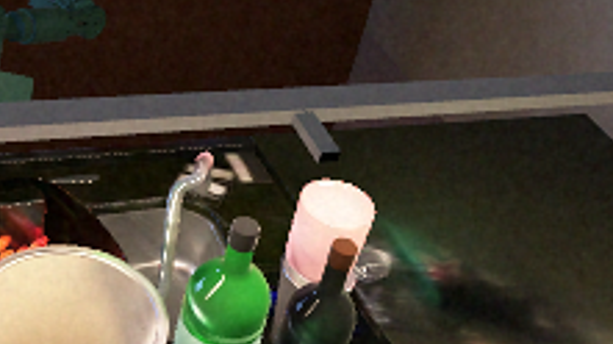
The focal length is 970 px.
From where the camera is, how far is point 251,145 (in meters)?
1.718

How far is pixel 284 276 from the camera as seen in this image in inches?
50.66

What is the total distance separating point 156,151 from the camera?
1638 mm

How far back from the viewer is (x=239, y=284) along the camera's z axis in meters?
1.070

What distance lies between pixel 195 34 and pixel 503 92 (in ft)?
6.732

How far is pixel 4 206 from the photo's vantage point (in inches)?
53.94

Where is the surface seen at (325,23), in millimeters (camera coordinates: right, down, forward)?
(57, -471, 3145)

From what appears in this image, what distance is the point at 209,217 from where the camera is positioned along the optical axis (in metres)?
1.580

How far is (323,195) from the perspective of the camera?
1.269 m

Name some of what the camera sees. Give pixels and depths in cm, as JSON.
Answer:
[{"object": "green gin bottle", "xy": [226, 320], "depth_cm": 106.6}, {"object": "metal ice bucket", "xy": [101, 320], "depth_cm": 116.1}]

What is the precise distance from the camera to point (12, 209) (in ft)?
4.526

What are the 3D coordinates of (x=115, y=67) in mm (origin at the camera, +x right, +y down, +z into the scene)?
(-582, -317, 2916)

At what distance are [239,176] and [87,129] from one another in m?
0.849
